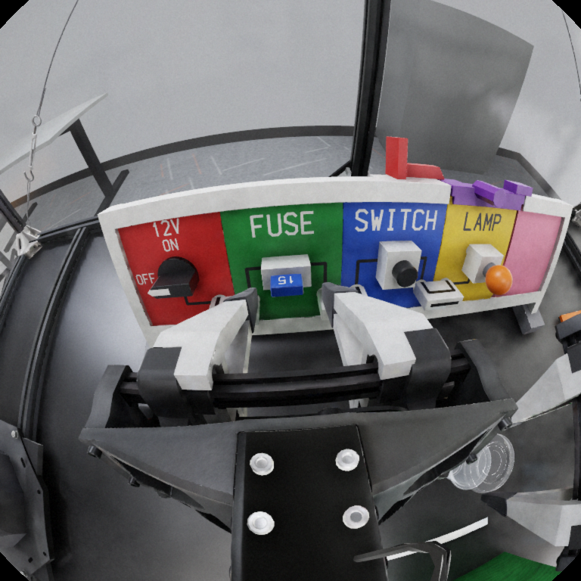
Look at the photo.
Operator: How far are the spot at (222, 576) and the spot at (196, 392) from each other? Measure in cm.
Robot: 22.0
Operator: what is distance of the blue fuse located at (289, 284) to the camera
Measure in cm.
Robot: 16.3
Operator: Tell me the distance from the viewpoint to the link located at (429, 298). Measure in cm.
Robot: 18.3
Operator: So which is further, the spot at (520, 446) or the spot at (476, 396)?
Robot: spot at (520, 446)
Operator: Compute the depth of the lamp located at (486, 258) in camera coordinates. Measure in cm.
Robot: 16.7
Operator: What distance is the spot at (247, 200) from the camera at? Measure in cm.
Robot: 15.8
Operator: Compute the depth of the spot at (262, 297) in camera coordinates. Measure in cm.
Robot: 20.3
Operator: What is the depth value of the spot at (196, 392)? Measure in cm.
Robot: 8.0
